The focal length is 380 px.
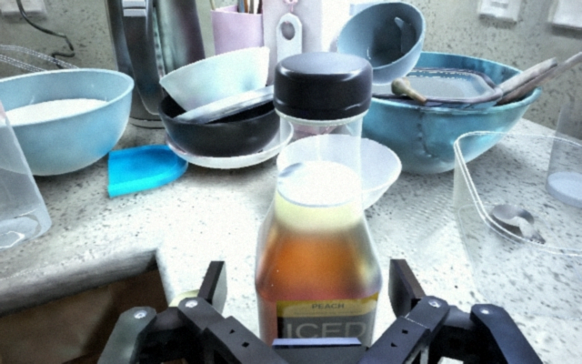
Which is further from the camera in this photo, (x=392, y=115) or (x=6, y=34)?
(x=6, y=34)

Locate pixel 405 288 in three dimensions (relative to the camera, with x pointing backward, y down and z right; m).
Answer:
(-0.172, 0.048, 0.052)

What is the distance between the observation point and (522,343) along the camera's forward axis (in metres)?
0.132

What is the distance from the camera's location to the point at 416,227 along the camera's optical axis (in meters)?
0.401

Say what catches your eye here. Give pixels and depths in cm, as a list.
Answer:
- light blue bowl [107, 126]: 46.7 cm
- white utensil [285, 46]: 52.8 cm
- steel spoon [500, 211]: 41.3 cm

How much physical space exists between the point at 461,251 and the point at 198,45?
492mm

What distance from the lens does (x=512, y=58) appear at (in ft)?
2.100

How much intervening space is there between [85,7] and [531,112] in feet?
2.794

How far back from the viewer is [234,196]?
456 millimetres

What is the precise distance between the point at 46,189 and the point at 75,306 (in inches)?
6.07

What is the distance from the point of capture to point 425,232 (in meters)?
0.395

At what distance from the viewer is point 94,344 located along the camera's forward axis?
45.0cm

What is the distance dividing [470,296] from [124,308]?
37.1 centimetres

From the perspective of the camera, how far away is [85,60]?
31.67 inches

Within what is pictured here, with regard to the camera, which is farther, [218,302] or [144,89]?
[144,89]

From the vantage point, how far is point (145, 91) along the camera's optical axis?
531 millimetres

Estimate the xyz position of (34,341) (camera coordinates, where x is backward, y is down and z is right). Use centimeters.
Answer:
(-41.2, 17.3, -27.8)

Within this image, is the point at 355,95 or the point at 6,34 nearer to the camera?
the point at 355,95
